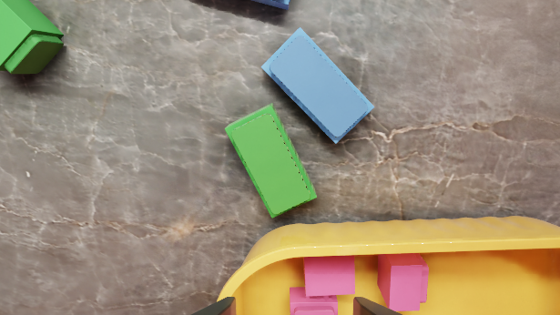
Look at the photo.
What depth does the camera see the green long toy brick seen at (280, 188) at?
approximately 9.2 in
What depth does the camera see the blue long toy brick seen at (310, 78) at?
approximately 8.7 in
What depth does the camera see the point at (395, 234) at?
approximately 8.8 in
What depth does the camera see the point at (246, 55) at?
approximately 9.5 in
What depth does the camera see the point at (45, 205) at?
approximately 10.4 in
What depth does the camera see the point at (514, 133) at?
approximately 9.9 in
